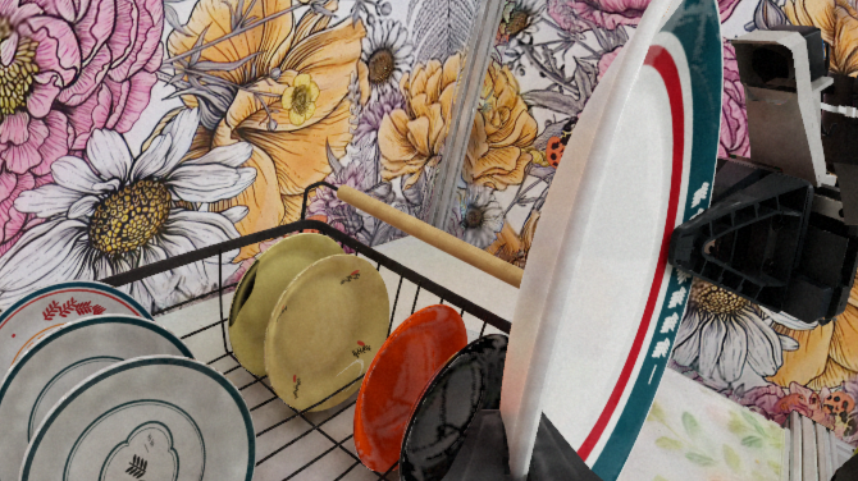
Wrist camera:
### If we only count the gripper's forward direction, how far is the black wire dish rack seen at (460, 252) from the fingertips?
12.4 inches

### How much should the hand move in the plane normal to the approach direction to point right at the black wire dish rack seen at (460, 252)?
Left: 1.0 inches; down: 3.9 inches

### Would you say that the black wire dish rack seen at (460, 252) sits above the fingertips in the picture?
Yes

